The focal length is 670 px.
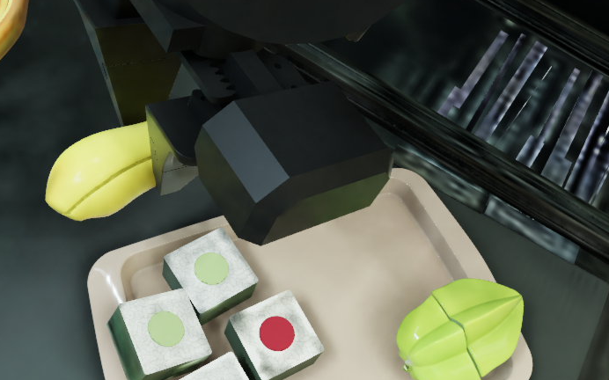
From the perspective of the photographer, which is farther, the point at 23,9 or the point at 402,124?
the point at 402,124

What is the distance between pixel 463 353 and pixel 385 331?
0.158ft

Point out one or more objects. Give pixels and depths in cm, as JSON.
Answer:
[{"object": "green toy", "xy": [440, 367], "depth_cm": 34.8}, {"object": "white-topped block", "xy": [211, 262], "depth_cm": 35.4}, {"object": "yellow toy", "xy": [92, 188], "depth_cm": 27.5}]

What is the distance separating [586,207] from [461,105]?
111 millimetres

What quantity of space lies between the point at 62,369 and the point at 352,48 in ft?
0.981

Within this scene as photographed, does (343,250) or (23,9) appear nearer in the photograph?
(23,9)

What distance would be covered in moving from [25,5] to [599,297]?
0.369 metres

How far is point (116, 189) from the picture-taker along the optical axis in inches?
11.03

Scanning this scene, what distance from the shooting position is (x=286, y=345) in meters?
0.339

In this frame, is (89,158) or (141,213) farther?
(141,213)

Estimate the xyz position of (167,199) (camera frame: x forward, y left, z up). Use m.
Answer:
(0.396, 0.081, -0.005)

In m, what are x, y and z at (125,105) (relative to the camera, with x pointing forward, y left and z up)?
(0.297, 0.080, 0.037)

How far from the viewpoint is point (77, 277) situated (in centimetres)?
35.9

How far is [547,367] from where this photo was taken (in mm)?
396

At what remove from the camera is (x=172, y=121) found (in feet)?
0.795

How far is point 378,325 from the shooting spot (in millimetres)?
382

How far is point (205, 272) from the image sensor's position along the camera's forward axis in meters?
0.350

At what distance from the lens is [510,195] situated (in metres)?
0.451
